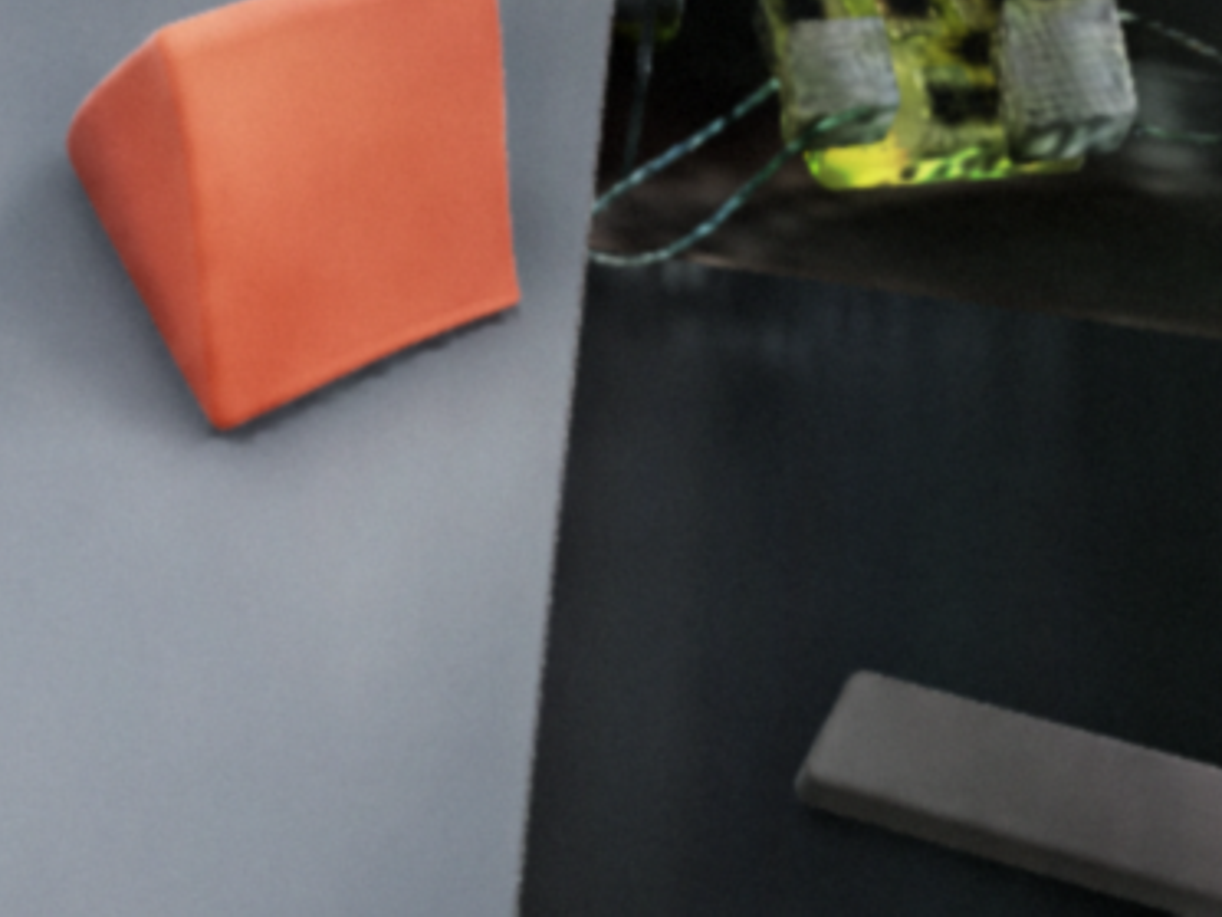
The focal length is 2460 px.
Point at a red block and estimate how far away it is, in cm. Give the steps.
Position in the image: (294, 139)
Edge pixels: (121, 260), (501, 94)
Apparent span = sqrt((501 - 121)**2 + (260 - 94)**2) = 415 px
True span ~ 5.2 cm
Distance from the camera = focal length * true span / apparent span = 2460 * 5.2 / 415 = 30.8 cm
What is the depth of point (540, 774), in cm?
105.7
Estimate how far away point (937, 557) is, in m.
1.131
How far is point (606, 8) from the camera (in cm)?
34.5
